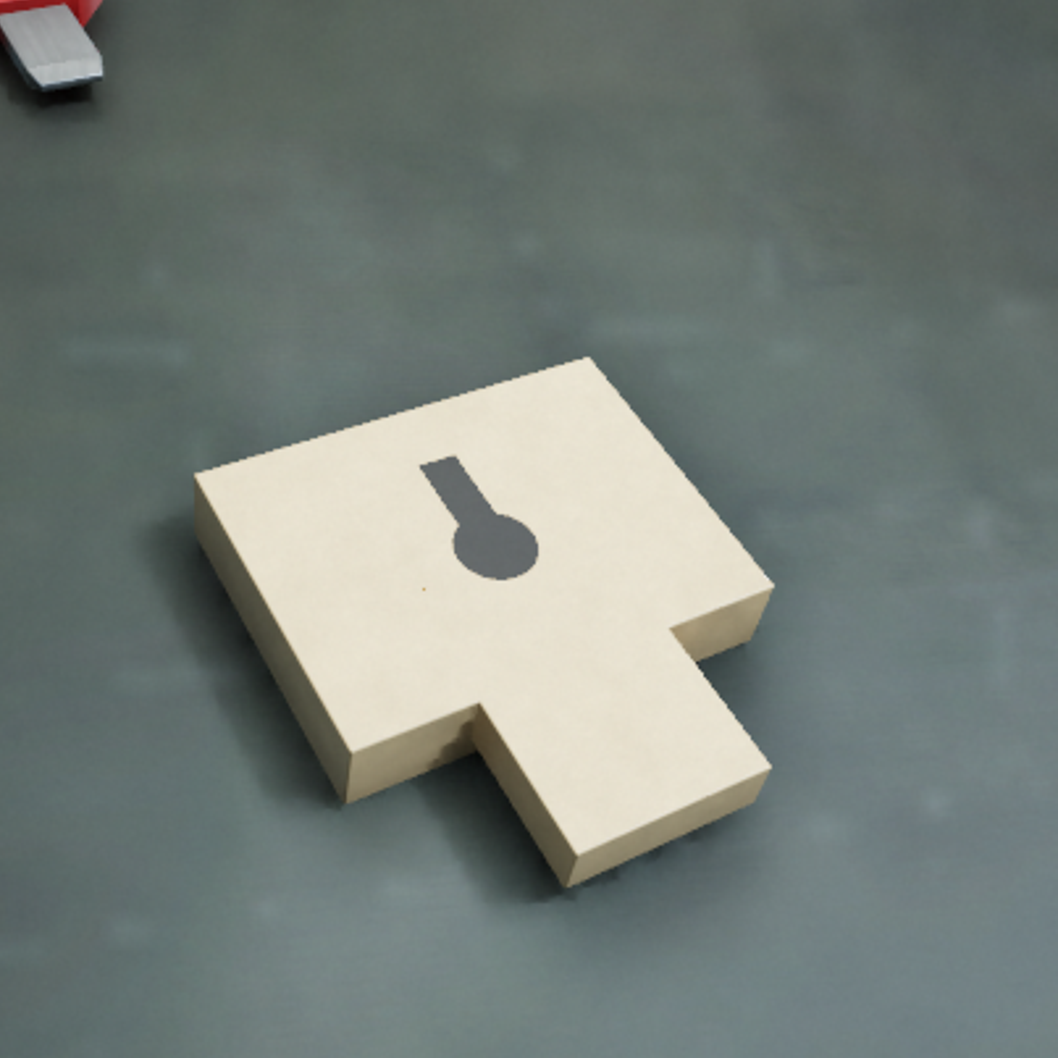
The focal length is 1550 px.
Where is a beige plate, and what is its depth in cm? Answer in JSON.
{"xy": [513, 521], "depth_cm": 16.2}
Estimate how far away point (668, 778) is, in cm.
14.3
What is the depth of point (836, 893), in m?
0.15
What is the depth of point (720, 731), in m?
0.15
